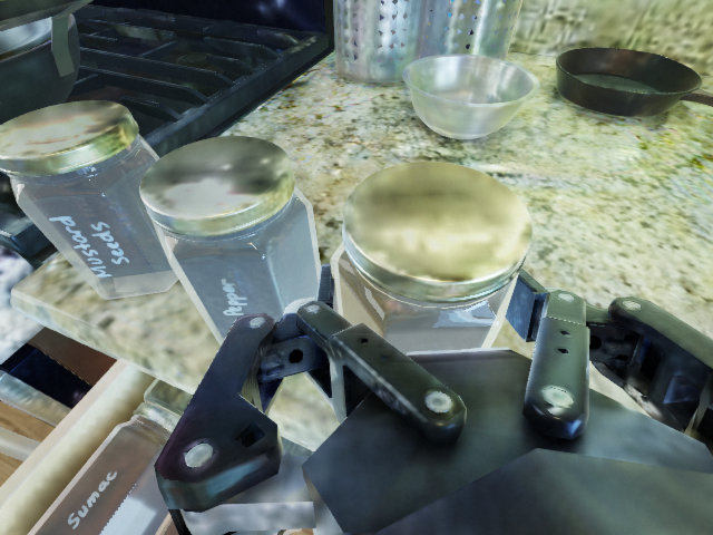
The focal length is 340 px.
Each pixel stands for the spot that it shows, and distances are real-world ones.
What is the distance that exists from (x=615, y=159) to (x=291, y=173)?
0.351 metres

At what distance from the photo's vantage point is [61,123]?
0.182m

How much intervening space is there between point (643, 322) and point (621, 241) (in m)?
0.204

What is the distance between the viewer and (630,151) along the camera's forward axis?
356 mm

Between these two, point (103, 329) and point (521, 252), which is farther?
point (103, 329)

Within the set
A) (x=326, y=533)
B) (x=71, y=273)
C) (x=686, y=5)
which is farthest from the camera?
(x=686, y=5)

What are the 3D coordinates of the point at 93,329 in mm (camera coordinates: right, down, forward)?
(-167, 39, 218)

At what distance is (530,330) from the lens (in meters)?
0.133

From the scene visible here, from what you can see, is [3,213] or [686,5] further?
[686,5]

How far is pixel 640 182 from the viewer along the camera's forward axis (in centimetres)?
32.0

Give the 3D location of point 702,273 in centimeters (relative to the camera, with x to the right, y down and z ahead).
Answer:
(24.7, 0.4, 24.7)

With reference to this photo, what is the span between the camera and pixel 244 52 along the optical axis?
47.2cm

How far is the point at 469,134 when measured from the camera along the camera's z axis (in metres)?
0.348

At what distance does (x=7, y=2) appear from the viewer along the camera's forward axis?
0.622ft

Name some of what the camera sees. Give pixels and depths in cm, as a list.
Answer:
- grate (182, 134): 33.6 cm
- small bowl (461, 93): 41.2 cm
- small black skillet (602, 84): 45.9 cm

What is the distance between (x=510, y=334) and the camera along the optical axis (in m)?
0.213

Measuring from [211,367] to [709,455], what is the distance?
0.371 feet

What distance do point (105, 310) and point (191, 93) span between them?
258 mm
